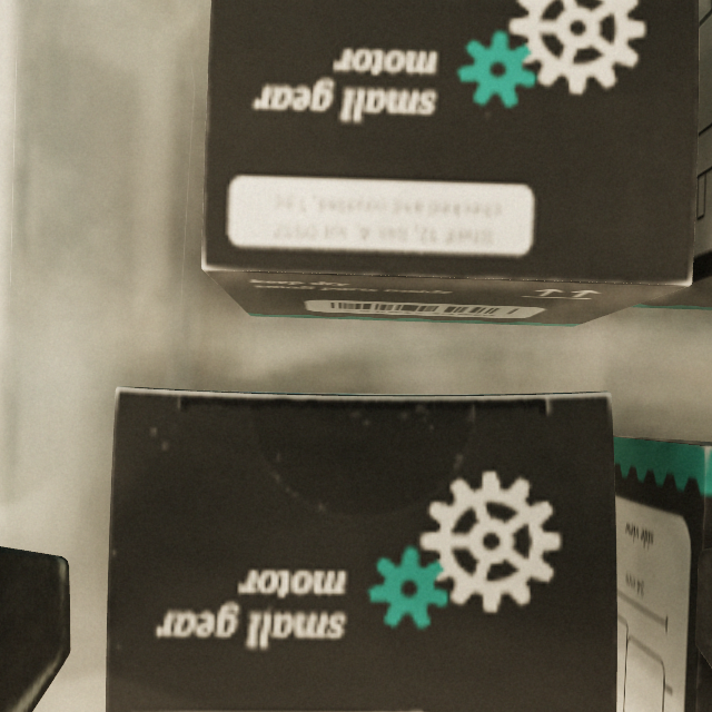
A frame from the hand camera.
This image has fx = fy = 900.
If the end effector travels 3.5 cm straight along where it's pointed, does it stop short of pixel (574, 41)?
no
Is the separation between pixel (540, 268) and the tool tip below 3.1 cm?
no
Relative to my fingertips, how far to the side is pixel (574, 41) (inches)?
0.9 in to the right
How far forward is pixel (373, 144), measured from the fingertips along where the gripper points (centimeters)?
1.4 cm
